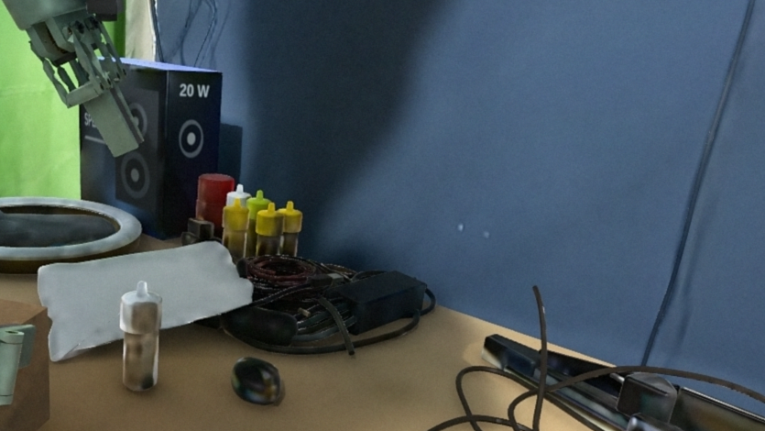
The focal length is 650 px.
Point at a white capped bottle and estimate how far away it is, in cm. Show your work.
Location: (146, 320)
Endpoints: (141, 281), (141, 390)
Size in pixels = 390 - 281 = 109 px
True size ≈ 8.4 cm
Depth = focal length × true size / size in pixels = 650 × 8.4 / 109 = 50.1 cm
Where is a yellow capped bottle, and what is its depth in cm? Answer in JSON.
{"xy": [274, 228], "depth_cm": 73.0}
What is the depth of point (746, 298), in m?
0.599
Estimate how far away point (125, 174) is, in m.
0.866
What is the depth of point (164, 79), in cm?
78.6
